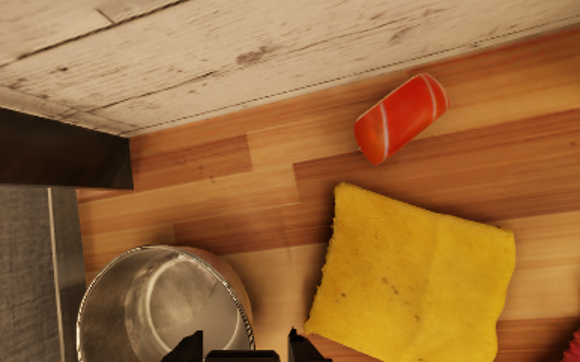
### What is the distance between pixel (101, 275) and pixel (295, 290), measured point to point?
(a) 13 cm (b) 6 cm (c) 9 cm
a

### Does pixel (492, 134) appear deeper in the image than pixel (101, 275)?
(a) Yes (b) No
a

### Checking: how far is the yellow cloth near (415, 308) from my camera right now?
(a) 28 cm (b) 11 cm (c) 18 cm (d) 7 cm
c

